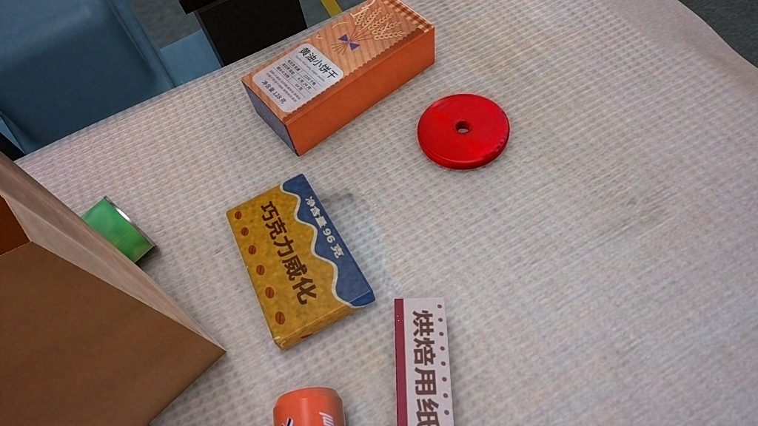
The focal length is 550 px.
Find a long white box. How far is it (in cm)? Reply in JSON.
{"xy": [430, 339], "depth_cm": 42.3}
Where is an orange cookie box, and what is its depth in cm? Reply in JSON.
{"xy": [365, 52], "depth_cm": 57.6}
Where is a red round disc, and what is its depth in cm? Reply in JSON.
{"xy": [442, 132], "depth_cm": 56.1}
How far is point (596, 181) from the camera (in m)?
0.52
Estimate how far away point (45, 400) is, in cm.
31.5
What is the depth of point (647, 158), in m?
0.53
